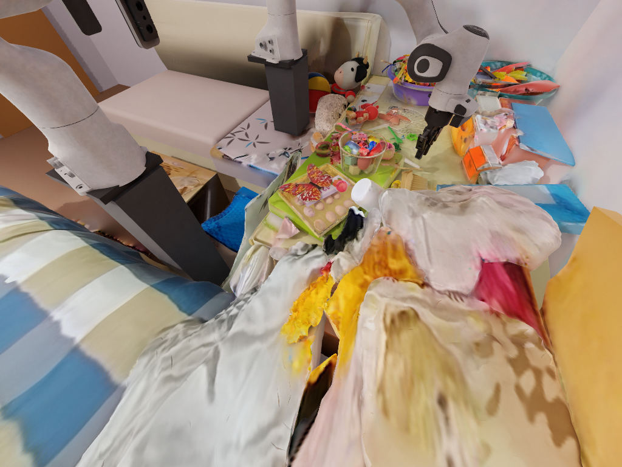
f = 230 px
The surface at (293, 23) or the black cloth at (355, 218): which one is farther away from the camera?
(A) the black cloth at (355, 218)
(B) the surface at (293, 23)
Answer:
(B) the surface at (293, 23)
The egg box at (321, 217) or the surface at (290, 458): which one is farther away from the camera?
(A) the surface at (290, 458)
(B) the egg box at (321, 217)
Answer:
(B) the egg box at (321, 217)
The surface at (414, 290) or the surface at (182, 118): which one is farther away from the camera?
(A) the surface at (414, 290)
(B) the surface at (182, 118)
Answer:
(B) the surface at (182, 118)
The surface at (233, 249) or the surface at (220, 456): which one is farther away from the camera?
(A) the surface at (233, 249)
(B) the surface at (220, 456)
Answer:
(A) the surface at (233, 249)
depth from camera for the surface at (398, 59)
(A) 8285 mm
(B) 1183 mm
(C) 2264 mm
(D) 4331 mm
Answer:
(B) 1183 mm
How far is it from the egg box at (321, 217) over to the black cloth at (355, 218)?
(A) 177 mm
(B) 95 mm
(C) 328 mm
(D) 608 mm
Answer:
(B) 95 mm
